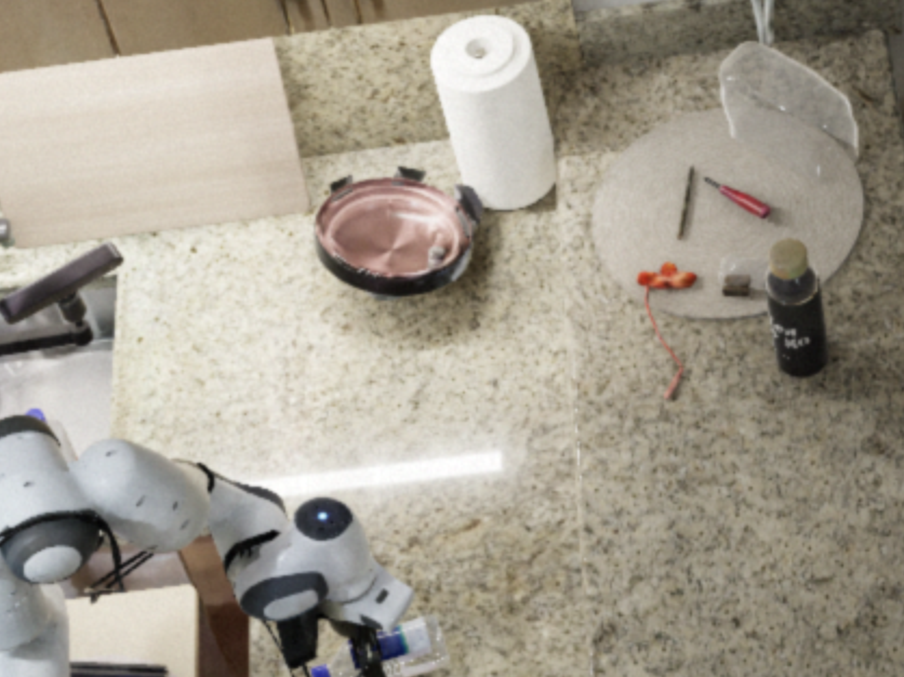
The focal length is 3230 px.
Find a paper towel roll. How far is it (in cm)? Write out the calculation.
Pixel: (507, 96)
Edges: (472, 17), (519, 207)
Apparent size = √((519 - 472)² + (207 - 17)²) = 196 px
Actual size ≈ 29.7 cm
Distance = focal length × actual size / apparent size = 3230 × 29.7 / 196 = 489.4 cm
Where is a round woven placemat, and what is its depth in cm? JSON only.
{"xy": [621, 234], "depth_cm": 451.7}
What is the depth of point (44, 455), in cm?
376.9
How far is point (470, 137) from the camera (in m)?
4.606
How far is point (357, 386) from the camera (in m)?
4.597
